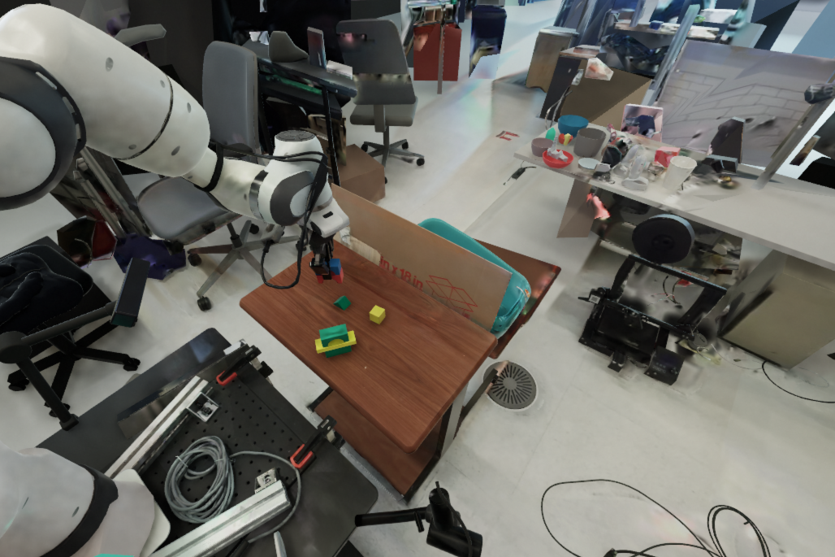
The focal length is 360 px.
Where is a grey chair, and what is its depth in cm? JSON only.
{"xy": [170, 205], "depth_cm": 160.9}
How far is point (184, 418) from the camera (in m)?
0.742
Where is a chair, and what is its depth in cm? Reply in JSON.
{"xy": [382, 64], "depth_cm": 219.8}
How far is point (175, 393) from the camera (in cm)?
79.9
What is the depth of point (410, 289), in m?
0.981
